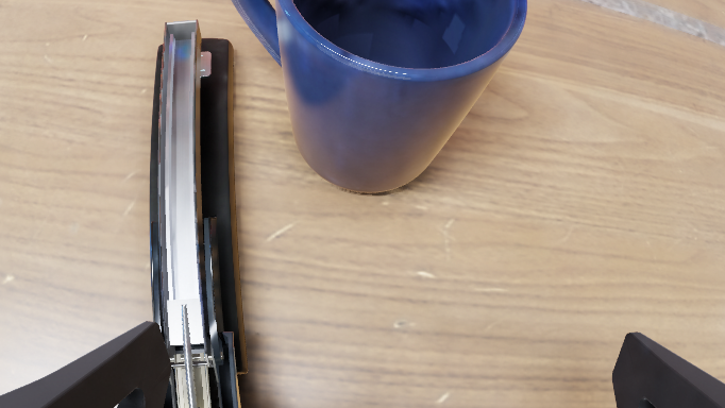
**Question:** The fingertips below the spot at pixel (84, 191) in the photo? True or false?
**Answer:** True.

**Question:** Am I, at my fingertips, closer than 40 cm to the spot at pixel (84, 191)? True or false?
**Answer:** True

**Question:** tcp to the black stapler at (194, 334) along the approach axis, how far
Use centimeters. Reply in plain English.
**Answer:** It's 5.3 cm.

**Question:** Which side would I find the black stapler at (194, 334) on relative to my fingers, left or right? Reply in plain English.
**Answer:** Left.

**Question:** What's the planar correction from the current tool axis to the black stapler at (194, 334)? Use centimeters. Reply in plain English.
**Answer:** It's 7.1 cm left and 4.5 cm down.

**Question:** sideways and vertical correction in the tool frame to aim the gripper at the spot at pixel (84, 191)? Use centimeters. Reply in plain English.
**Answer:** You'd move 14.1 cm left and 1.9 cm down.

